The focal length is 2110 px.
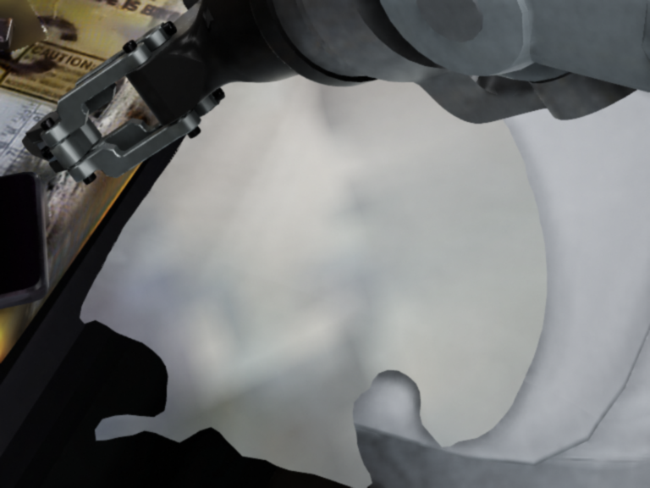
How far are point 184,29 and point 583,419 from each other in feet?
1.23

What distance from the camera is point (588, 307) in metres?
1.10

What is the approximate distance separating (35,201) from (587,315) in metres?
0.29

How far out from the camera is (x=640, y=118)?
1.18 meters

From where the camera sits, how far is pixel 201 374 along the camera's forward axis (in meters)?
1.10

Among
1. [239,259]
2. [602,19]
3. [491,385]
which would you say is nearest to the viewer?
[602,19]

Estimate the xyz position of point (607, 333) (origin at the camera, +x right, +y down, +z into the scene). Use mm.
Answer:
(146, 46, 1088)

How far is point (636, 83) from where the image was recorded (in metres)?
0.60

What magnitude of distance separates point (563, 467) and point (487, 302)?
108mm

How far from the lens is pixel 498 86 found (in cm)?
68.5

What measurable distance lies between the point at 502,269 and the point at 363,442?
165mm

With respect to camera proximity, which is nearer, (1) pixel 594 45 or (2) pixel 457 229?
(1) pixel 594 45

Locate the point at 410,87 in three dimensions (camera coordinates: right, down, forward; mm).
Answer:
(48, -88, 1185)

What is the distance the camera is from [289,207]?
1149mm

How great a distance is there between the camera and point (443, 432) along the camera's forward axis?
1056 millimetres

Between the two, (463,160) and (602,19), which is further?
(463,160)

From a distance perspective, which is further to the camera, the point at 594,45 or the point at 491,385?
the point at 491,385

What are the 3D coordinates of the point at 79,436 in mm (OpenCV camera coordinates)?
(-212, 166, 1822)

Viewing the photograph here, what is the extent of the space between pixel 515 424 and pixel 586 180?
0.525 ft

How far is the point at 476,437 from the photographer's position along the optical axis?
105.1 centimetres

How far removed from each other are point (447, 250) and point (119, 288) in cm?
17.9

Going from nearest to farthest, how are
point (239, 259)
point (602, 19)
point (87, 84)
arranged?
point (602, 19), point (87, 84), point (239, 259)

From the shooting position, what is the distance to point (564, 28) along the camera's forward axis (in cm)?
60.0
